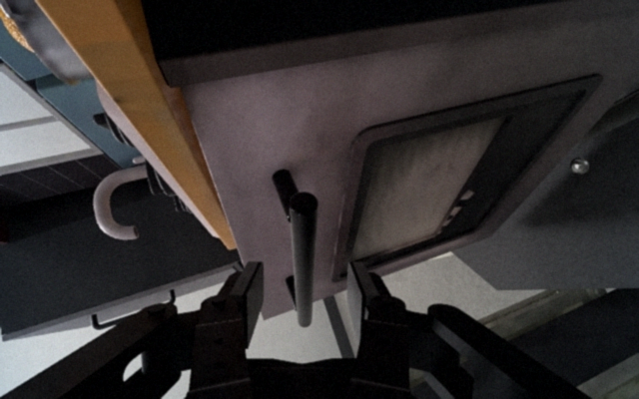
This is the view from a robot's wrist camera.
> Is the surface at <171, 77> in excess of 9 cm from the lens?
Yes
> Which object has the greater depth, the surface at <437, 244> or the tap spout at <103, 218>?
The tap spout at <103, 218>
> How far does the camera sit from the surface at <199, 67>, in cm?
Approximately 11.8 cm
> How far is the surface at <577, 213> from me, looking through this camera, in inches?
Approximately 15.1 in
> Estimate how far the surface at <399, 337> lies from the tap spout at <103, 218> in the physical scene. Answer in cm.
Approximately 64.3 cm
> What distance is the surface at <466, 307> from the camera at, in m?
Approximately 0.920 m
